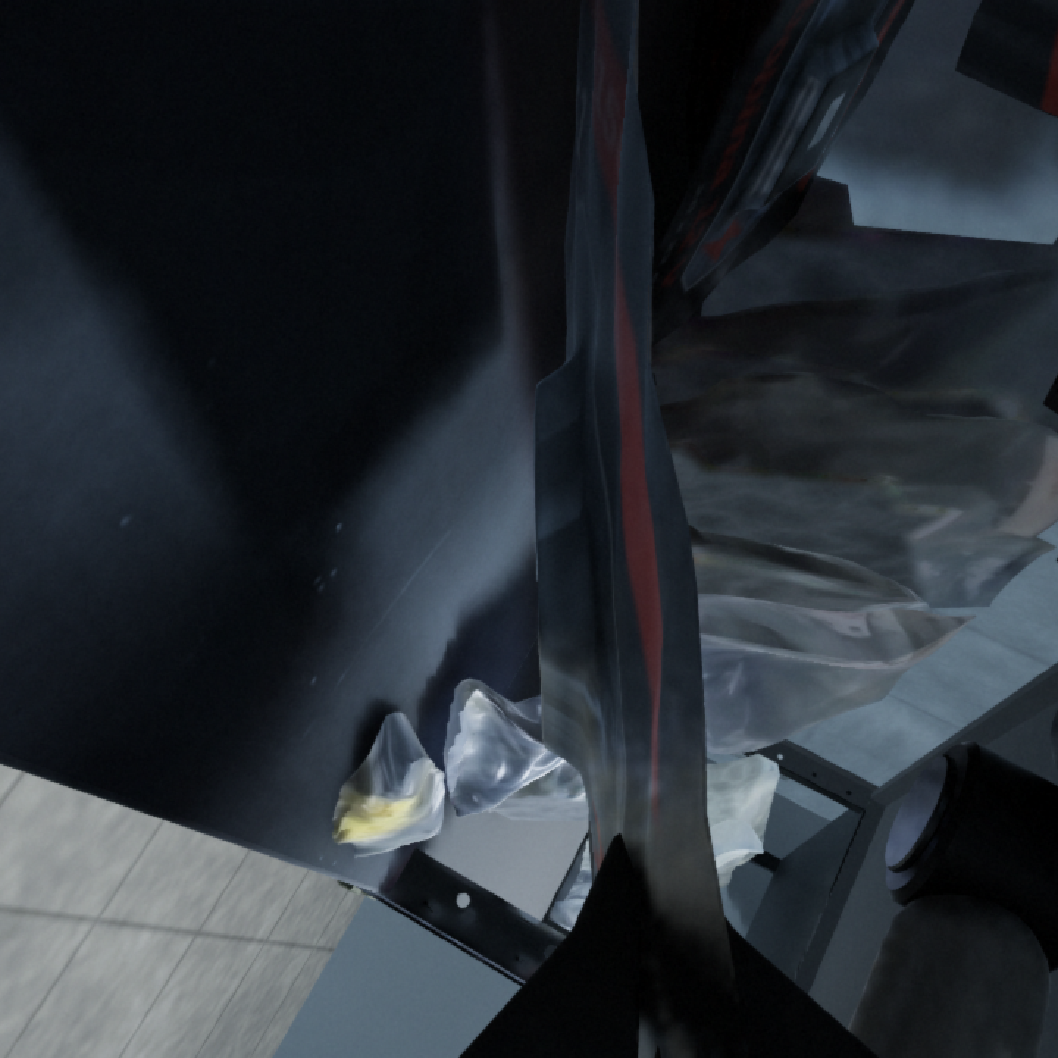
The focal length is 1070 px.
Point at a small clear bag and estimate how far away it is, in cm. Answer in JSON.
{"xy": [388, 789], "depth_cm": 41.3}
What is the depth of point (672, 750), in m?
0.10
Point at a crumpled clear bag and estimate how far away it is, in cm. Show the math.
Position in the image: (481, 744)
Endpoints: (470, 679), (511, 793)
Size in the image = sqrt((511 - 470)**2 + (793 - 679)**2) = 121 px
Real size ~ 6.1 cm
Distance from the camera = focal length * real size / size in the image = 1070 * 6.1 / 121 = 53.9 cm
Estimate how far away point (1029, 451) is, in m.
0.54
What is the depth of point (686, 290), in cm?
46.8
